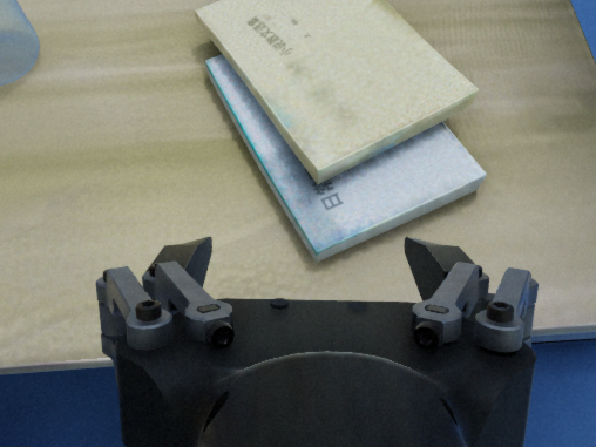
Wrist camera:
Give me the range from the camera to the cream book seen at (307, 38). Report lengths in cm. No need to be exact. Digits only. 44
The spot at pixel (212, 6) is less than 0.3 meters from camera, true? nope
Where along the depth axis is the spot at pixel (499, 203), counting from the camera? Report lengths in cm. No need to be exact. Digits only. 42
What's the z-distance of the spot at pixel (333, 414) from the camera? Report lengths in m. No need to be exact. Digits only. 0.08
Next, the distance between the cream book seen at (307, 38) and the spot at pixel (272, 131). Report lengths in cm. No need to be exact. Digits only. 8
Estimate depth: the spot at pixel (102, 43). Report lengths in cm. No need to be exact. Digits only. 48
